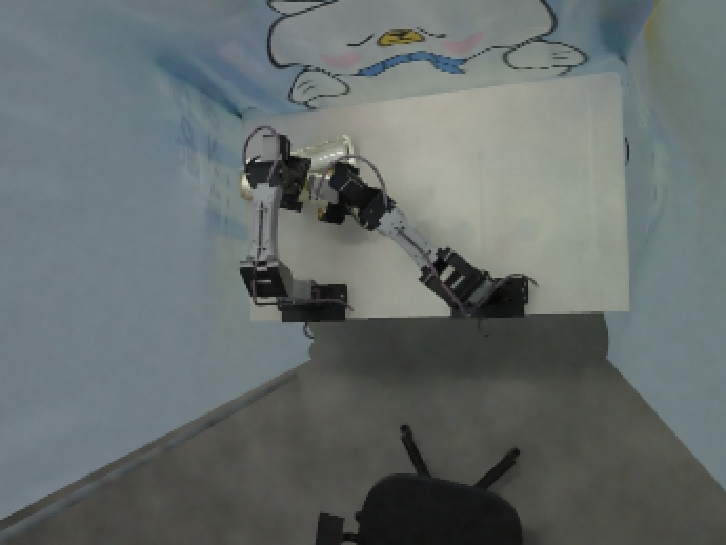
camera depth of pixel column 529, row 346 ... 274cm
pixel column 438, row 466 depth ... 280cm
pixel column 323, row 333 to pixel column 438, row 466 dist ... 63cm
